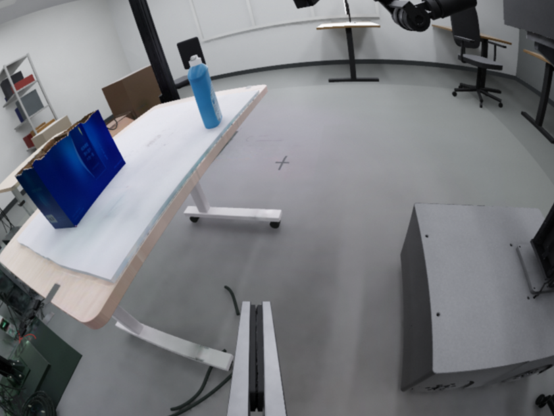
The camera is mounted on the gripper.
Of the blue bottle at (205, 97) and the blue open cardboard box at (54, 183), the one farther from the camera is the blue bottle.
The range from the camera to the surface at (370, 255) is 104.8 centimeters.
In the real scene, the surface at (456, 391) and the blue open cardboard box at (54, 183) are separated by 124.0 centimeters, point to point.
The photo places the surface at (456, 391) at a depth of 55.4 centimeters.
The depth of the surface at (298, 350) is 80.0 centimeters.
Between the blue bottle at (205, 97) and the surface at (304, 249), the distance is 77.5 centimeters.
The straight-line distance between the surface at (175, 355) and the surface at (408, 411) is 85.5 centimeters.
